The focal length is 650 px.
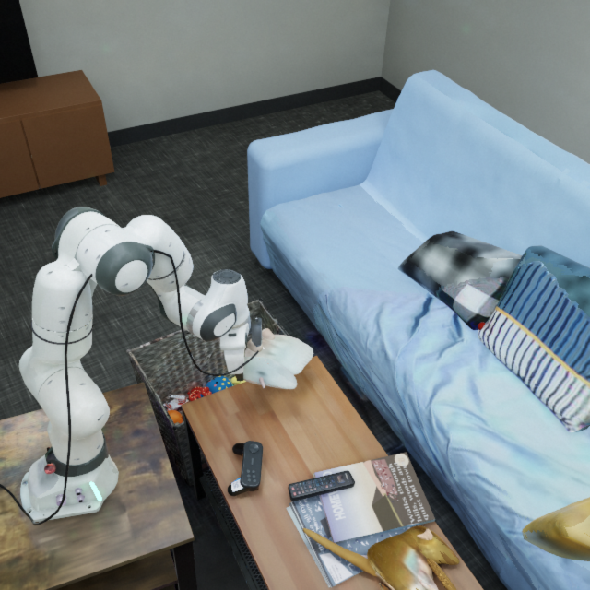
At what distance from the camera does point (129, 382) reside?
2565 mm

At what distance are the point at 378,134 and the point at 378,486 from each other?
63.42 inches

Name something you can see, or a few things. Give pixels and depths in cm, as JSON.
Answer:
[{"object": "magazine", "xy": [392, 502], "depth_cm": 165.8}, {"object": "black remote control", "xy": [320, 483], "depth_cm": 167.1}, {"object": "checked cushion", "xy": [465, 271], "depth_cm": 216.6}]

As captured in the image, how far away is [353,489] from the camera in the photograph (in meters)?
1.684

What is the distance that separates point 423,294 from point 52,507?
1418 mm

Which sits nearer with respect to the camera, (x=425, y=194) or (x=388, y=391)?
(x=388, y=391)

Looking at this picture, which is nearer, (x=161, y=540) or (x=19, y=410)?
(x=161, y=540)

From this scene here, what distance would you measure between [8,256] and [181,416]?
137.1cm

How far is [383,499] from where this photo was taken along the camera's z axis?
1.665 metres

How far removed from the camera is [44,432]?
5.488ft

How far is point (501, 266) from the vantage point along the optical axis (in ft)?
6.934

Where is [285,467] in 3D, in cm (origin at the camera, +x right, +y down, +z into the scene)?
(-2.6, 46.4, 174.5)

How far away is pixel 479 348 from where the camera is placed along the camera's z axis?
214.8cm

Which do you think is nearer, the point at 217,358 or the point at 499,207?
the point at 499,207

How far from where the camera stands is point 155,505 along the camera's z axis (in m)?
1.533

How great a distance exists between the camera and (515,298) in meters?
2.039

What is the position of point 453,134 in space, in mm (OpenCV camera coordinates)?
(599, -610, 2463)

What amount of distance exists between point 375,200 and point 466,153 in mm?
500
